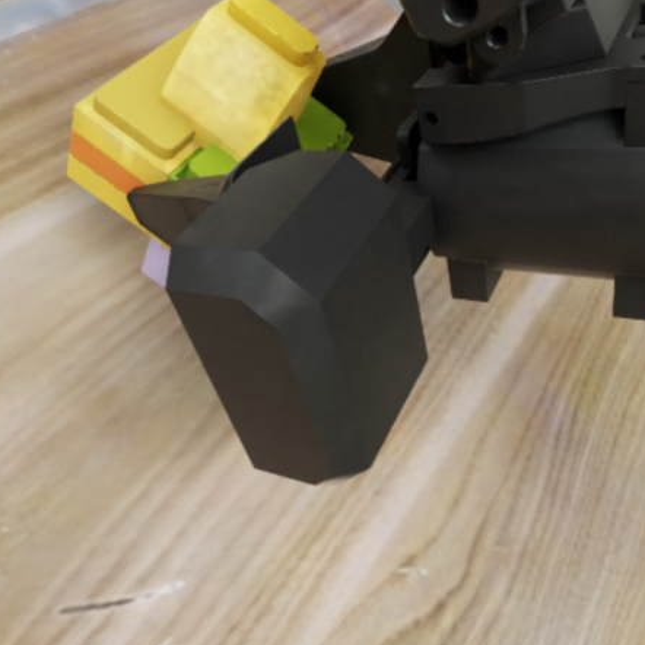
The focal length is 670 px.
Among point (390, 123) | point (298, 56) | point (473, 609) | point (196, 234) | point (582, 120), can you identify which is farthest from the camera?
point (473, 609)

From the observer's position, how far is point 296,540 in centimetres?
23.8

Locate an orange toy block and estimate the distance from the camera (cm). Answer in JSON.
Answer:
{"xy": [120, 174], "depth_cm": 20.4}

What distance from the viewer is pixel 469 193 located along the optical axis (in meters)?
0.155

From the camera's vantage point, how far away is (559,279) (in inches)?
14.87

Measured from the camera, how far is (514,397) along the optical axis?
31.8 centimetres

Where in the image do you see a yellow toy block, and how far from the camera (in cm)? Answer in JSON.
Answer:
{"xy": [159, 137], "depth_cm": 19.3}

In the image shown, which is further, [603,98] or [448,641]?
[448,641]

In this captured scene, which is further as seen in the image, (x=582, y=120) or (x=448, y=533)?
(x=448, y=533)

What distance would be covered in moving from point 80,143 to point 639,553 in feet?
0.950

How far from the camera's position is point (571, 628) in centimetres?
26.8

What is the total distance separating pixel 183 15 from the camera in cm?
35.0

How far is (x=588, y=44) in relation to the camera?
0.130m

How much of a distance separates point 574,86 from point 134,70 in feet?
0.421

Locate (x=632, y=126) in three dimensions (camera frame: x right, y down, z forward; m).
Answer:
(0.060, -0.038, 0.132)

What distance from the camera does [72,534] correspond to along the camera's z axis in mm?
208

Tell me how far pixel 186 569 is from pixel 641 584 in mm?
209

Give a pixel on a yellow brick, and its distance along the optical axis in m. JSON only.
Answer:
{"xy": [242, 83], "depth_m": 0.192}

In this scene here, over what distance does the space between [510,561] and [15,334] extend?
0.210 meters

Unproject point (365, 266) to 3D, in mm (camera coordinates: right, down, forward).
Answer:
(8, -10, 122)
